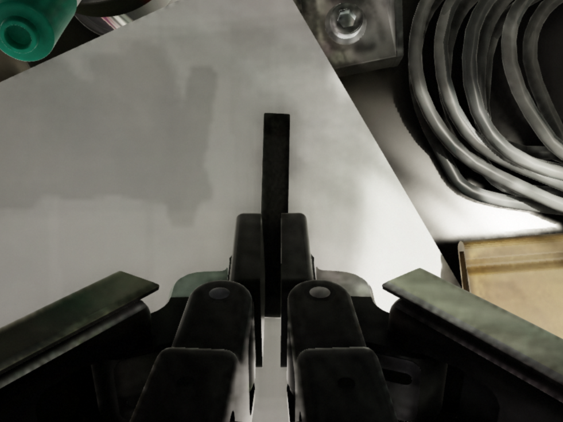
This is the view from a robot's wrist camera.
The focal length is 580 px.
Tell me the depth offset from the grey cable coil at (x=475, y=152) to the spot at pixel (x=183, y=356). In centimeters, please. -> -14.5 cm
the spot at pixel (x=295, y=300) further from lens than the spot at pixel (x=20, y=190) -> no
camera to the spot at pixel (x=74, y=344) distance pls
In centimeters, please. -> 9.1 cm
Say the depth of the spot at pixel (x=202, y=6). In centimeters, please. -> 20.3 cm
